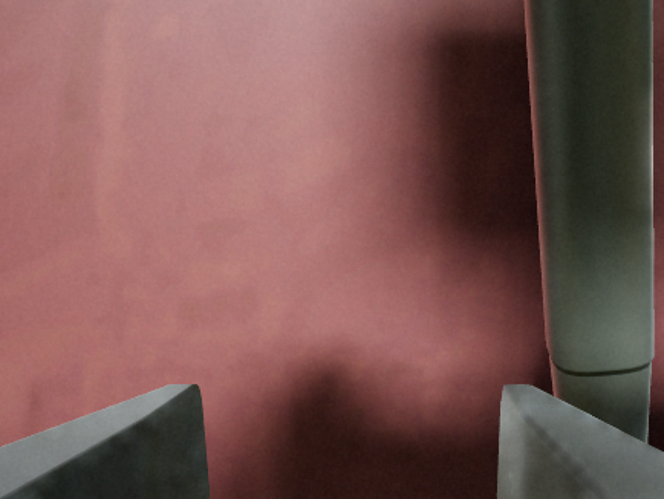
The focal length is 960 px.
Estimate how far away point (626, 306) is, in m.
0.128
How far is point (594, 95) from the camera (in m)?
0.117
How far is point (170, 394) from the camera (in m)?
0.080
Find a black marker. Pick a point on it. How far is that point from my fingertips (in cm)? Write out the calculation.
Where the fingertips would meet: at (352, 445), depth: about 9.0 cm
Black marker: at (571, 8), depth: about 11.4 cm
Forward = object depth - fingertip depth = 11.4 - 9.0 = 2.4 cm
Right of the fingertips: about 2.5 cm
Down from the fingertips: about -4.6 cm
Total distance = sqrt(forward^2 + right^2 + down^2) = sqrt(2.4^2 + 2.5^2 + (-4.6)^2) = 5.8 cm
